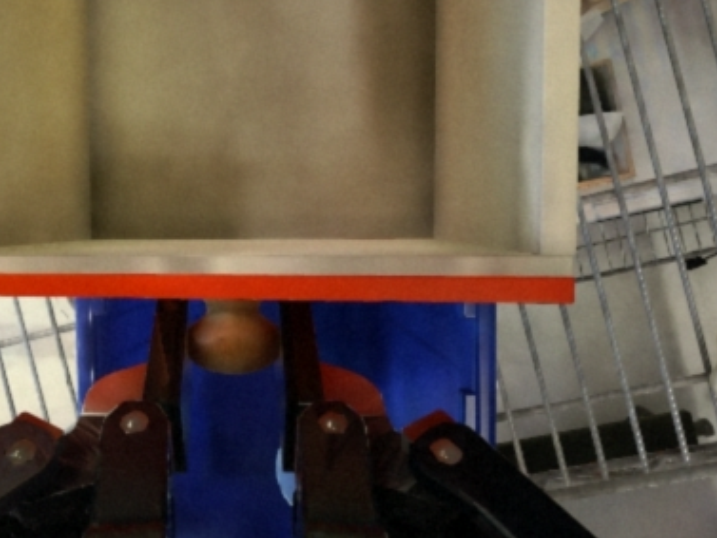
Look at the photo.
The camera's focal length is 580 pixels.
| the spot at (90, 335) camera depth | 0.19 m |
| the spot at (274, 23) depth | 0.17 m |
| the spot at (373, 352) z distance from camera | 0.33 m |
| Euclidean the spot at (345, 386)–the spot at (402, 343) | 0.17 m |
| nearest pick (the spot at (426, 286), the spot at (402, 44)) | the spot at (426, 286) |
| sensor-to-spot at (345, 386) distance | 0.12 m |
